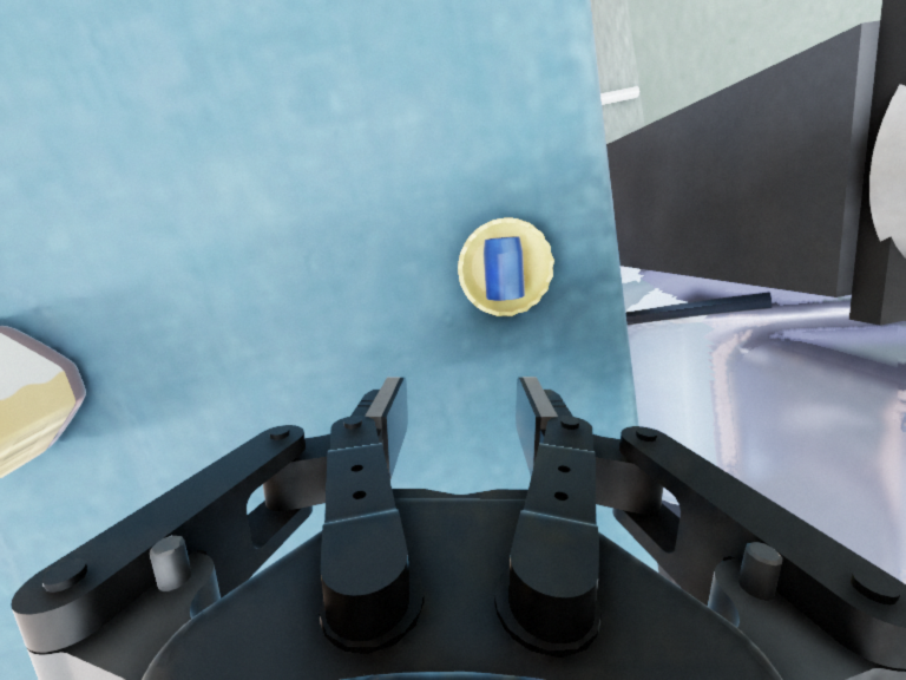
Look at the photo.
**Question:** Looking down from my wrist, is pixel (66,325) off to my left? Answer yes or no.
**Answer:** Yes.

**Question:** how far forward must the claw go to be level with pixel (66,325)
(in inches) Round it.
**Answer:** 2 in.

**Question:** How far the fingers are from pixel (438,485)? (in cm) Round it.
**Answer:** 11 cm.

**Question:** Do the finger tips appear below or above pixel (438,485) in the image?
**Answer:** Above.

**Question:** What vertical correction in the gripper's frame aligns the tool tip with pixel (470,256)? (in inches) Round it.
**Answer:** Up by 2 in.

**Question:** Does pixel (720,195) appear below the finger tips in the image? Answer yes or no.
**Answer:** No.

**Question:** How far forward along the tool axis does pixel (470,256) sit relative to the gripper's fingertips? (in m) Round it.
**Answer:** 0.07 m.

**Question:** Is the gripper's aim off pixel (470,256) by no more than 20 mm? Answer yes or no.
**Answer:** No.

